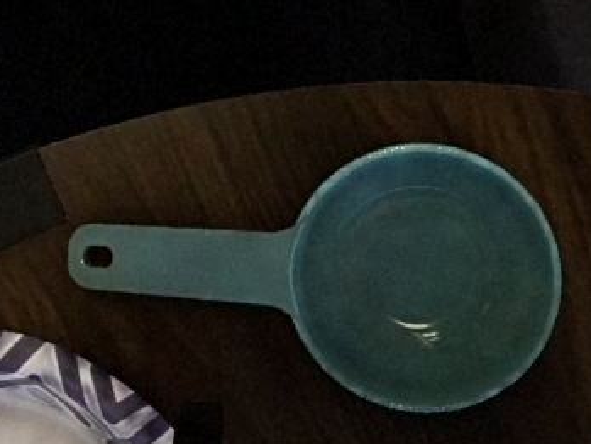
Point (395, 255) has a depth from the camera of 13.8 inches.
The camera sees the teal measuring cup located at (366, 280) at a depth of 13.9 inches.
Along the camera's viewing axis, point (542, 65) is 45.3 inches out.
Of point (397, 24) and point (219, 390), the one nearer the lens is point (219, 390).
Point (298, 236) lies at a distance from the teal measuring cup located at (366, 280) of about 1.6 inches.
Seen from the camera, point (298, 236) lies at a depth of 12.6 inches.
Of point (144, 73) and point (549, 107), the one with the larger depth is point (144, 73).
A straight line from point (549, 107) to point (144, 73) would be 43.1 inches long.
